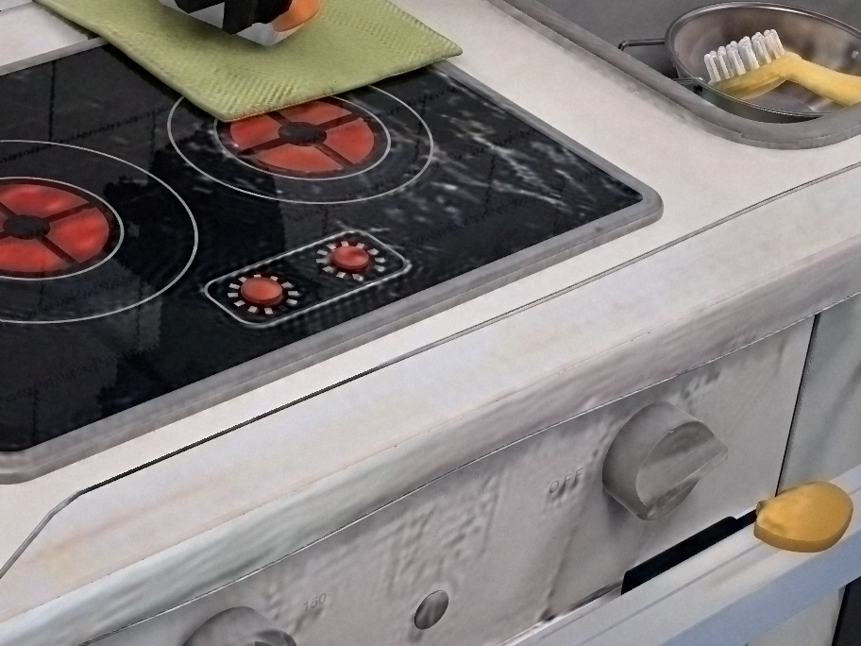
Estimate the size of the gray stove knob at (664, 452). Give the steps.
Actual size ≈ 3.8 cm
Edge pixels: (617, 500), (697, 419)
Size in the image = √((697 - 617)² + (500 - 419)²) = 114 px
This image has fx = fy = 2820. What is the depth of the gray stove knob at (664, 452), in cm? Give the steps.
Depth = focal length × actual size / size in the image = 2820 × 3.8 / 114 = 94.0 cm
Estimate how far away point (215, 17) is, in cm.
101.3
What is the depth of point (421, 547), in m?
0.880
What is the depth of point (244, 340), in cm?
85.6
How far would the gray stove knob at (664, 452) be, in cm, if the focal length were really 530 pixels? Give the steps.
Depth = focal length × actual size / size in the image = 530 × 3.8 / 114 = 17.7 cm
